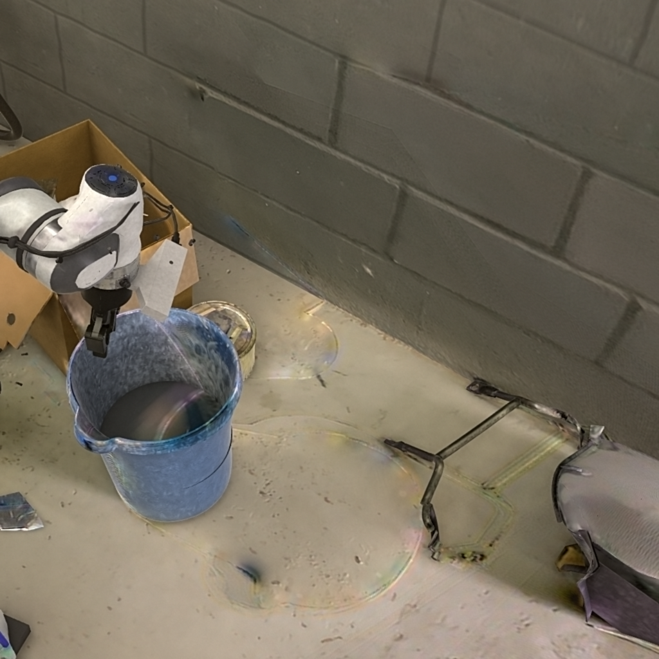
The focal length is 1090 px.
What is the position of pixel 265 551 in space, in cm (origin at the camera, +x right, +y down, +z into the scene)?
(-11.1, 38.3, 188.4)

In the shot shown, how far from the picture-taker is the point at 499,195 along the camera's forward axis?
1795mm

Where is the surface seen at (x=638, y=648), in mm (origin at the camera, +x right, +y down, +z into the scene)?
(520, 536, 1833)

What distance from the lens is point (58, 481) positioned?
76.10 inches

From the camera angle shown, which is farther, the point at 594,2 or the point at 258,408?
the point at 258,408

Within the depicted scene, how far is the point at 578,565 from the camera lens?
6.132 feet

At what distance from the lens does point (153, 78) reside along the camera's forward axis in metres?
2.088

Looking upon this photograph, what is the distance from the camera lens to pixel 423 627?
5.978 feet

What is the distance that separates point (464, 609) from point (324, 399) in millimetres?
481

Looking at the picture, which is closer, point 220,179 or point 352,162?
point 352,162

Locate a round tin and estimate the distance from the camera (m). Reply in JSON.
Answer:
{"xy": [245, 358], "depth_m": 2.052}

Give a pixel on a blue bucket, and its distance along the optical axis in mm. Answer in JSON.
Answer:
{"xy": [188, 371], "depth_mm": 1914}

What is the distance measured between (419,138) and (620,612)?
851 millimetres

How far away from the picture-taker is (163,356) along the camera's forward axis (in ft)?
6.217

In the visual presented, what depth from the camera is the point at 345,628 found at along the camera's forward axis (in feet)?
5.935

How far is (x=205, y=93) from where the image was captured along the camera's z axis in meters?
2.033

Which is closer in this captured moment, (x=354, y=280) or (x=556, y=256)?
(x=556, y=256)

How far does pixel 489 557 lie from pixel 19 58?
139.2 centimetres

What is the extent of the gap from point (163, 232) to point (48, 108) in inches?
19.07
